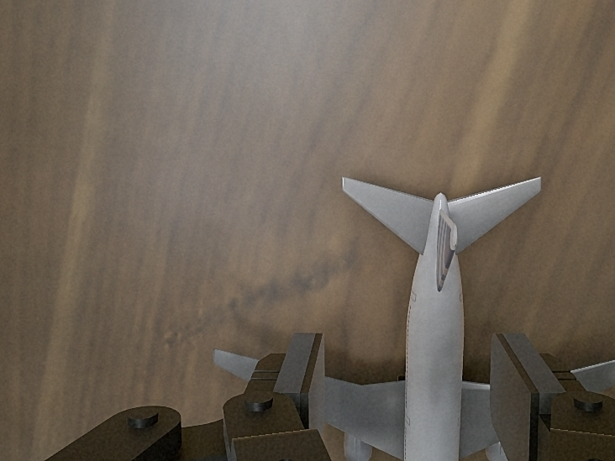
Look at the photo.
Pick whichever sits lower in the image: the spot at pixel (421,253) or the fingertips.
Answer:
The fingertips are lower in the image.
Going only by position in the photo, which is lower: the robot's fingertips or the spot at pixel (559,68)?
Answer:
The robot's fingertips are lower in the photo.
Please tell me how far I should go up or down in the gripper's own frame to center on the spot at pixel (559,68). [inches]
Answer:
Target offset 3 inches up.
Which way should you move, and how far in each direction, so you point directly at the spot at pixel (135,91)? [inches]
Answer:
3 inches to the left and 3 inches up should do it.
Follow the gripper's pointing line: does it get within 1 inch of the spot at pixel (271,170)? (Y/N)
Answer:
N
